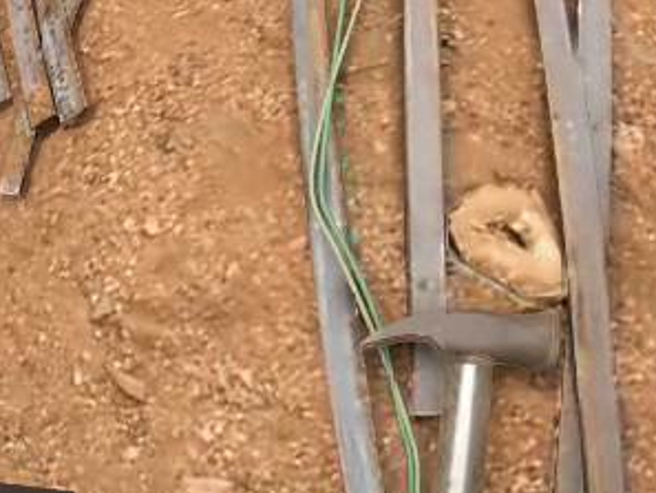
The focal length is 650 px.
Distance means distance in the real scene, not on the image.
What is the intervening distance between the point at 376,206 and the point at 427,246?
33 millimetres

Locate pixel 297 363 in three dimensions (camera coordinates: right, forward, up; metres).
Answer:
(-0.015, 0.306, -0.055)

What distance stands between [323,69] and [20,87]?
0.186 m

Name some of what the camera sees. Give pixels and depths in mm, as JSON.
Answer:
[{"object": "long metal strip", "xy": [429, 197], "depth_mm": 308}]

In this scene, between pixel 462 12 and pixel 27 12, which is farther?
pixel 27 12

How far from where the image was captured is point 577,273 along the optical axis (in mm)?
281

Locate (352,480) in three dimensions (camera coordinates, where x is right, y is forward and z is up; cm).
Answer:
(0.9, 28.0, -10.5)

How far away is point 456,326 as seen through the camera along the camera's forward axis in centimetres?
26.8

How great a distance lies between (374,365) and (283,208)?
8.9cm

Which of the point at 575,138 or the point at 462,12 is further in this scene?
the point at 462,12

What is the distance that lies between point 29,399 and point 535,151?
296 millimetres

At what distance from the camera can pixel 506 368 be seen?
28.9cm

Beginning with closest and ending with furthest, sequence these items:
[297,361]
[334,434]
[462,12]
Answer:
[334,434] < [297,361] < [462,12]

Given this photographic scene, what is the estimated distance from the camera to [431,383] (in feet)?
0.949

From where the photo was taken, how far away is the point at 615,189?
0.985ft

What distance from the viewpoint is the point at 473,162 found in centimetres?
31.5

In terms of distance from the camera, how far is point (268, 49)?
1.140ft

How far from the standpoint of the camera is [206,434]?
1.000ft
